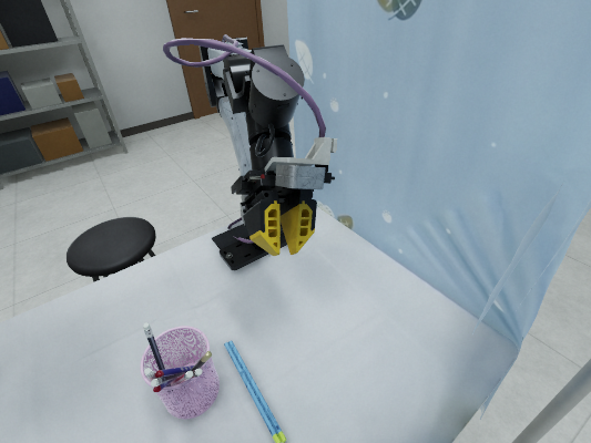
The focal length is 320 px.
Find the depth of the dark striped pencil @ 155,351.
around 14.4 inches
Please tell me the depth of the surface at 489,346 as seen from the camera.
around 20.2 inches
How far is it from the light blue pencil @ 245,370 over to the surface at 539,325?
around 55.8 inches
Judge whether the surface at 245,161 lies more than 60 inches away from the camera. Write 1 for yes and 0 for no.
0
